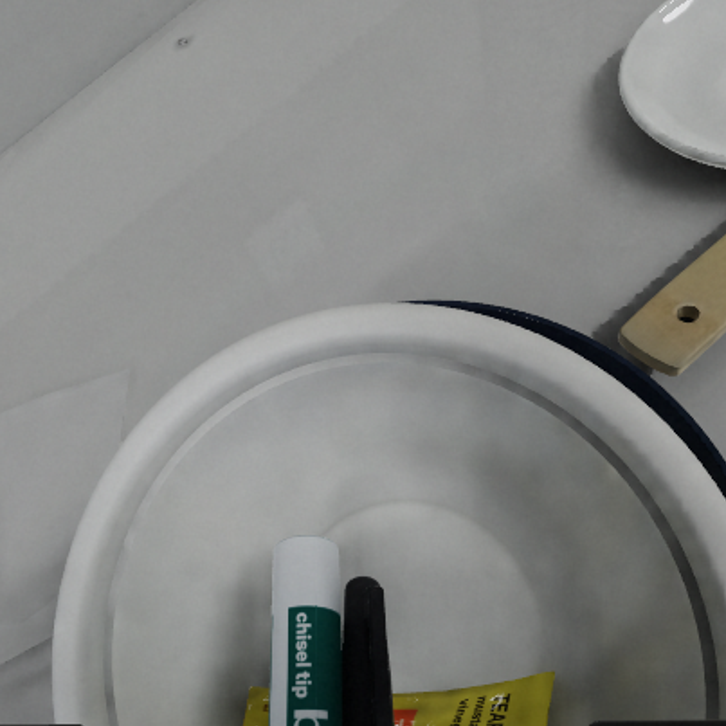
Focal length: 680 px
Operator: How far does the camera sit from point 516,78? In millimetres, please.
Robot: 356
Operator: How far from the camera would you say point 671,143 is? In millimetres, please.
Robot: 283
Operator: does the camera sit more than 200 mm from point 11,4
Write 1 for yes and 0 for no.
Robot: 1
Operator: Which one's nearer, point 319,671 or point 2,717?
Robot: point 319,671
